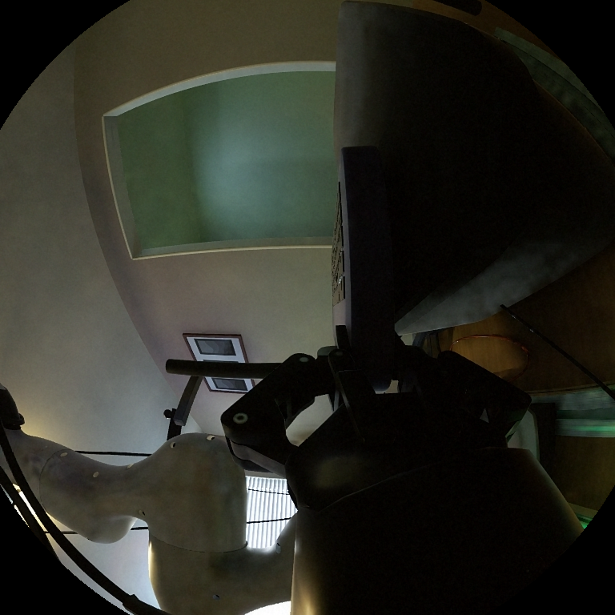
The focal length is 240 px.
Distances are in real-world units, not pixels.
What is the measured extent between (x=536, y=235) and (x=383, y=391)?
123mm

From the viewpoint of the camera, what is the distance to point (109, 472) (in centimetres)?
15.9

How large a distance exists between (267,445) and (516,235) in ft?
0.40

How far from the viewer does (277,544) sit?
0.522 ft

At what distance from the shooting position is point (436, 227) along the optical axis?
0.10 metres

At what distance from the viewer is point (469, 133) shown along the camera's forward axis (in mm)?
61

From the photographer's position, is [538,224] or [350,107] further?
[350,107]

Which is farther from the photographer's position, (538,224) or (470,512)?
(538,224)

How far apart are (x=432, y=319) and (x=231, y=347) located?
1.48 m

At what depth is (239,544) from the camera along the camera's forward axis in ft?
0.51

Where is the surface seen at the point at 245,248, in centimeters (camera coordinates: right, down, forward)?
(-30.2, -28.6, 114.0)

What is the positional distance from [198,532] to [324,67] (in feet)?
4.38

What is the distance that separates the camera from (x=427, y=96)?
0.08 m

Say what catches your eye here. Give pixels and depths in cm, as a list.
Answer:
- dark rectangular panel [356,295]: 13.1 cm

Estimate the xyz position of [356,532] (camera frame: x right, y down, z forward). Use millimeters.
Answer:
(9, 41, 30)

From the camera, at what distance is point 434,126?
83 millimetres

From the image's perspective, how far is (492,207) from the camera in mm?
62

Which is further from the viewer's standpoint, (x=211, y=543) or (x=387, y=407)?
(x=211, y=543)
